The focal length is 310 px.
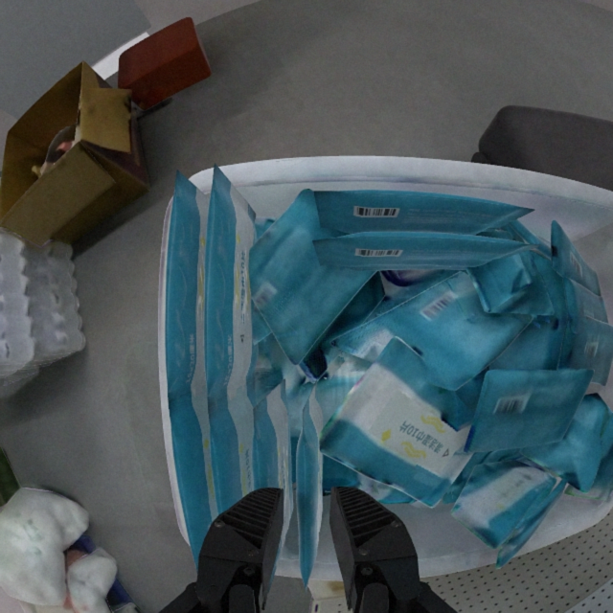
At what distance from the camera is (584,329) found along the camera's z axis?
0.161 meters

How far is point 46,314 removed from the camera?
66.7cm

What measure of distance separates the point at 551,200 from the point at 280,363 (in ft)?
0.864

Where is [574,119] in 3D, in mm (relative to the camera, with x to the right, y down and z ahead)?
(639, -447, 429)

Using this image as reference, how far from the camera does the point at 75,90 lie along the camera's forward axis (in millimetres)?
608

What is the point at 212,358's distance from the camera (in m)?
0.148

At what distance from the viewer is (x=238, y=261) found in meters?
0.181

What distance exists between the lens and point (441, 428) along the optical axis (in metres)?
0.189

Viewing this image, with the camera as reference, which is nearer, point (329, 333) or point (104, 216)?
point (329, 333)

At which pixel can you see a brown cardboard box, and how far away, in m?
(60, 192), 0.563 m

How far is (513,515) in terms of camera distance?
147 millimetres

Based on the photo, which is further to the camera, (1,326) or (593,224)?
(1,326)

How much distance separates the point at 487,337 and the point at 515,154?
0.551 meters

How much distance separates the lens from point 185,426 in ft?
0.510

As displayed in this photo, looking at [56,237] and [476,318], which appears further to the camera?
[56,237]

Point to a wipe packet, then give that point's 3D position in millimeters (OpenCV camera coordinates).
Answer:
[505,418], at (138, 77, 171)

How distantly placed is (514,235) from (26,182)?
1.245 metres

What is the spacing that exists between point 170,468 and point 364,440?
14.4 centimetres

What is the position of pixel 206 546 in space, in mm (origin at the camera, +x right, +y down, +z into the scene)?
(-35, 84, 80)
